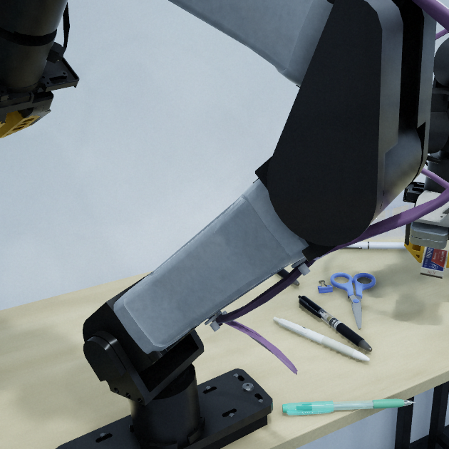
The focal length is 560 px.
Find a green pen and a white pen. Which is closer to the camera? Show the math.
Green pen: pixel (288, 408), depth ≈ 56.4 cm
White pen: pixel (297, 328), depth ≈ 69.0 cm
Comparison: 56.4 < 69.0
Answer: green pen
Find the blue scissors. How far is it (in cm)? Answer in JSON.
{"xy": [357, 304], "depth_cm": 74.5}
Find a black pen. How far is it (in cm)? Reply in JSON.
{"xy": [339, 328], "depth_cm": 68.7}
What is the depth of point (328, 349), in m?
0.666
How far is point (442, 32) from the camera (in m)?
0.661
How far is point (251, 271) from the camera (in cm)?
36.2
